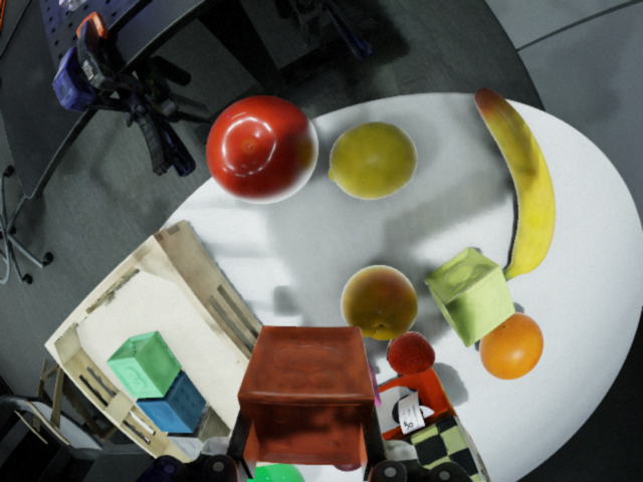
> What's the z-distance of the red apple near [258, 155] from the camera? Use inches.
Around 5.8 inches
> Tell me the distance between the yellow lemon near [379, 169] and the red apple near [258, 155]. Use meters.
Around 0.072 meters
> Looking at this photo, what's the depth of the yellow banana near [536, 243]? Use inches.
Around 7.6 inches
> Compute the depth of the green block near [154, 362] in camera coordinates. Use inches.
Around 9.3 inches
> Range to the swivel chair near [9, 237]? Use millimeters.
Around 845 millimeters
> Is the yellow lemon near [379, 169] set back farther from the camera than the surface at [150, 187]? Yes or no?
No
